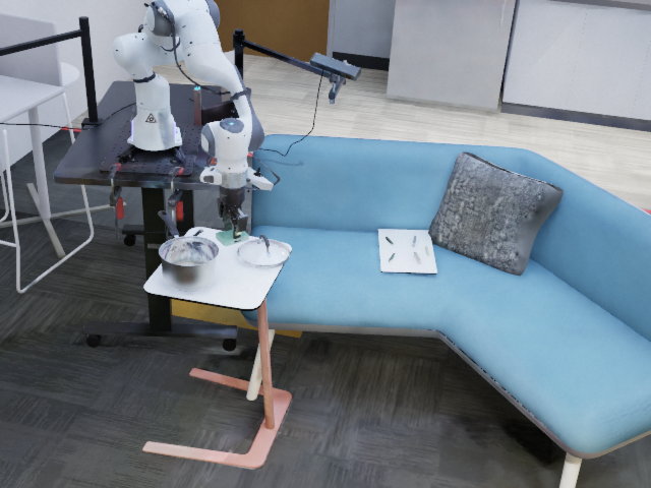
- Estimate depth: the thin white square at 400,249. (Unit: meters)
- 3.00 m.
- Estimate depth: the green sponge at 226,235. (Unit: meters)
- 2.39 m.
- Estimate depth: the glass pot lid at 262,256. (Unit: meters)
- 2.56 m.
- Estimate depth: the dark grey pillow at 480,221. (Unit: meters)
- 2.95 m.
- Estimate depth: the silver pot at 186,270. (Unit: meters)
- 2.36 m.
